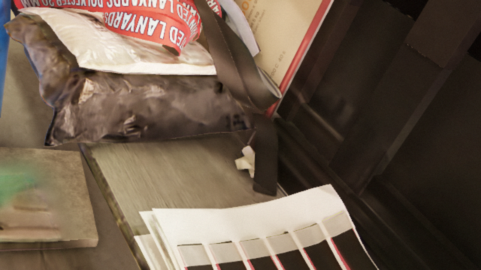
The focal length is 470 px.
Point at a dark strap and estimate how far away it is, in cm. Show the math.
Position in the image: (267, 145)
Edge pixels: (262, 114), (262, 187)
Apparent size = 187 - 114 = 73 px
Physical size ≈ 9.2 cm
Distance from the camera = focal length · physical size / apparent size = 470 · 9.2 / 73 = 59.2 cm
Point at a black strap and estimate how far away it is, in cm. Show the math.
Position in the image: (237, 59)
Edge pixels: (202, 25), (268, 107)
Apparent size = √((268 - 202)² + (107 - 25)²) = 105 px
Physical size ≈ 12.3 cm
Distance from the camera = focal length · physical size / apparent size = 470 · 12.3 / 105 = 55.1 cm
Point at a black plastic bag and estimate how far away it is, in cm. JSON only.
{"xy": [107, 109], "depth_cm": 47.2}
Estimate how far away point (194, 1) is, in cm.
51.4
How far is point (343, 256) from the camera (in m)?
0.47
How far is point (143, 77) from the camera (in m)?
0.47
